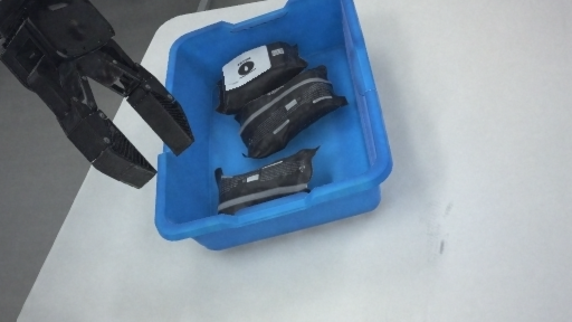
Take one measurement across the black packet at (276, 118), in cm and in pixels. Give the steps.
True span ≈ 12.5 cm
Endpoints: (241, 139), (333, 87)
Span in pixels = √((333 − 241)² + (139 − 87)²) = 106 px
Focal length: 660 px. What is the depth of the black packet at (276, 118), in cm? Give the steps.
Distance from the camera = focal length × true span ÷ span in pixels = 660 × 12.5 ÷ 106 = 77.8 cm
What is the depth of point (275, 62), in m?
0.788
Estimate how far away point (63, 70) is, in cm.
55.4
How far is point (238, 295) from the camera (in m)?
0.653
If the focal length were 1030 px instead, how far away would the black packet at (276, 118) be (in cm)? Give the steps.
Distance from the camera = focal length × true span ÷ span in pixels = 1030 × 12.5 ÷ 106 = 121.5 cm
